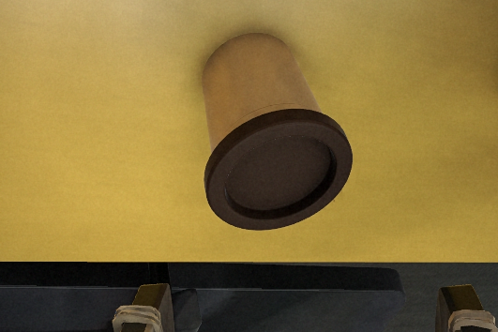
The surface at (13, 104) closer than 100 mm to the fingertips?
nope
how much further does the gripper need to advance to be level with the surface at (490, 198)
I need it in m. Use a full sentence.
Only counting the approach direction, the surface at (490, 198) is forward of the fingertip plane by 0.170 m.
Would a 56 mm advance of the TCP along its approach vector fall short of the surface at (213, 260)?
yep
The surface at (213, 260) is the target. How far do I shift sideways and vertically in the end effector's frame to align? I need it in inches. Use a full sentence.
To line the gripper up with the surface at (213, 260) in its own frame, it should move 1.7 in left and 2.8 in down.
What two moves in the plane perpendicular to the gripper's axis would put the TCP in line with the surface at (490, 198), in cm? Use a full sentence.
The alignment correction needed for the surface at (490, 198) in the end effector's frame is 10.0 cm right and 5.3 cm down.
